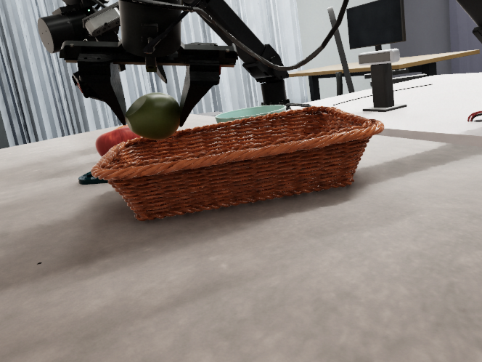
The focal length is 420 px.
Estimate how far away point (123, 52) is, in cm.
40.9
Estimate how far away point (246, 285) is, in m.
0.275
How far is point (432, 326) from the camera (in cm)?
20.9
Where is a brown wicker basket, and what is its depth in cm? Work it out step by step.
Position in the image: (292, 167)
Edges: (109, 184), (368, 139)
Span in the image = sqrt((368 - 109)^2 + (184 - 139)^2) = 263 px
True span ≈ 25.2 cm
Distance = focal length * true span / span in the image = 420 * 25.2 / 263 = 40.2 cm
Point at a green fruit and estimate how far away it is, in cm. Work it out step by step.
Position in the image: (157, 118)
Edges: (124, 116), (179, 116)
Span in the image = 179 - 124 = 55 px
True span ≈ 5.9 cm
Distance = focal length * true span / span in the image = 420 * 5.9 / 55 = 45.1 cm
